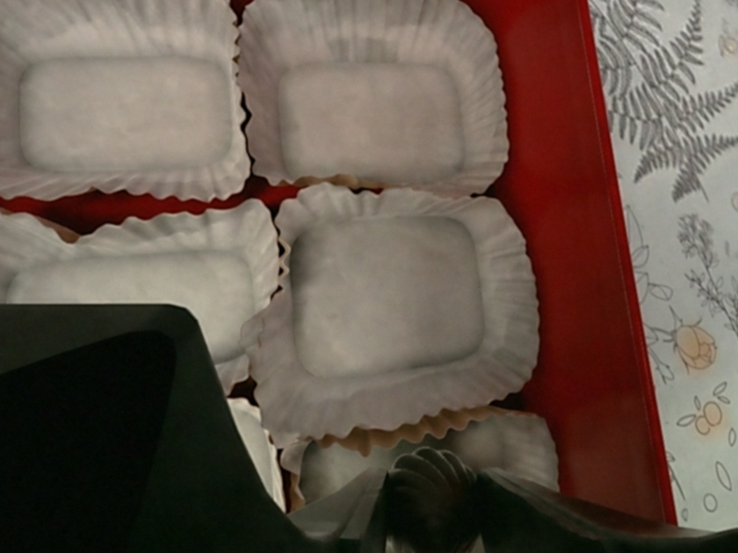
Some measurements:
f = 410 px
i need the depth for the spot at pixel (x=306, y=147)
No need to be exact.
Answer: 14 centimeters
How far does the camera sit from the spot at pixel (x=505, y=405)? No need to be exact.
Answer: 14 centimeters
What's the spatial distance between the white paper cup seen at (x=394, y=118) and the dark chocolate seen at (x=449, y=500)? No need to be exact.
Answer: 12 centimeters
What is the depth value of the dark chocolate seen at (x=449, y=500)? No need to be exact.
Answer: 10 centimeters
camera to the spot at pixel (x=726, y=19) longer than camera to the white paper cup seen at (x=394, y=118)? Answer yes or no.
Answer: yes
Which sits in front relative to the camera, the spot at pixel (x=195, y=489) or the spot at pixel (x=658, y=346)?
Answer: the spot at pixel (x=195, y=489)
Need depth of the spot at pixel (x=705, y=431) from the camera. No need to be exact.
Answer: 15 centimeters
